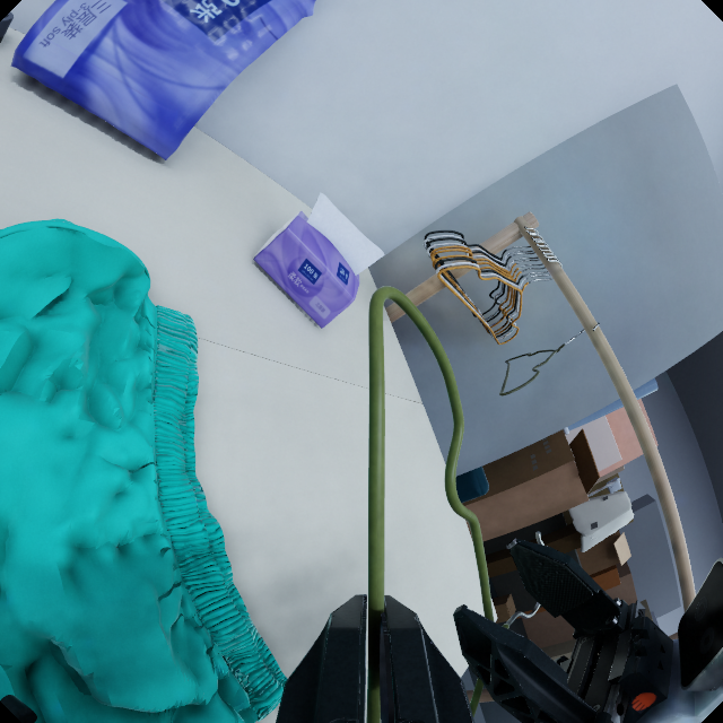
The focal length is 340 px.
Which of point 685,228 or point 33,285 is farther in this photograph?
point 685,228

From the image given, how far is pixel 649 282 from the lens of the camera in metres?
0.691

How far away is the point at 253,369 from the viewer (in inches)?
11.30

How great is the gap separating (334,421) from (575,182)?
0.782 meters

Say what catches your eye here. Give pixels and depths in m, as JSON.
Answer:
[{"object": "wooden clothes rack", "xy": [607, 356], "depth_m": 0.432}, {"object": "small purple tissue pack", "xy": [313, 246], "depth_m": 0.369}, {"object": "olive hanger", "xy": [377, 512], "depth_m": 0.080}]

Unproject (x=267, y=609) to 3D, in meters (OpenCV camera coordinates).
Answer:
(-0.061, 0.161, 0.176)

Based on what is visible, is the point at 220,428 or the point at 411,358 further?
the point at 411,358

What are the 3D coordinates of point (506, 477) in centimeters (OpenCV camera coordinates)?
(54.7, 43.7, 116.1)

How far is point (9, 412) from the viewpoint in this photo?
0.098 m

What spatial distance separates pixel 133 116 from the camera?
227mm

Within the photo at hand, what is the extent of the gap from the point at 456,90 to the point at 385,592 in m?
0.740

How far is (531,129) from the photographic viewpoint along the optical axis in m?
0.554

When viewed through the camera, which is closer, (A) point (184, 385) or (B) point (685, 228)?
(A) point (184, 385)

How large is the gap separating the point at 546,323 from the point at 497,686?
88.7 cm

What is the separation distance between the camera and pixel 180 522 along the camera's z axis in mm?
157

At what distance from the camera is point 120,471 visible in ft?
0.449

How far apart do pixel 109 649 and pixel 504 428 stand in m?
1.090

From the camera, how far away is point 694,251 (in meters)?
0.606
